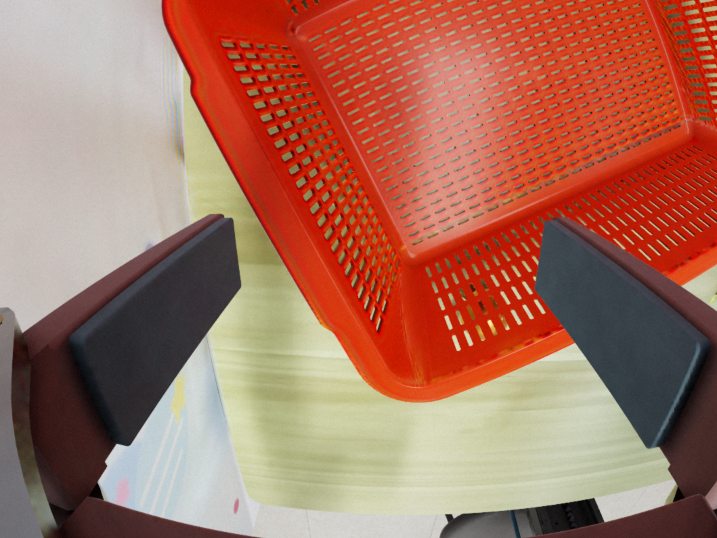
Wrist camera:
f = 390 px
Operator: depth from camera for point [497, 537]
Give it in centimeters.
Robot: 87.7
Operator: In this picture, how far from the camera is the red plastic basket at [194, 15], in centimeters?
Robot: 14.3
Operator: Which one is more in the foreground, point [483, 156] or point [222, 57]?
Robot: point [222, 57]
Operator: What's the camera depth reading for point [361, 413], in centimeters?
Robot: 35.7
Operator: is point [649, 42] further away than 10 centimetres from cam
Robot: yep
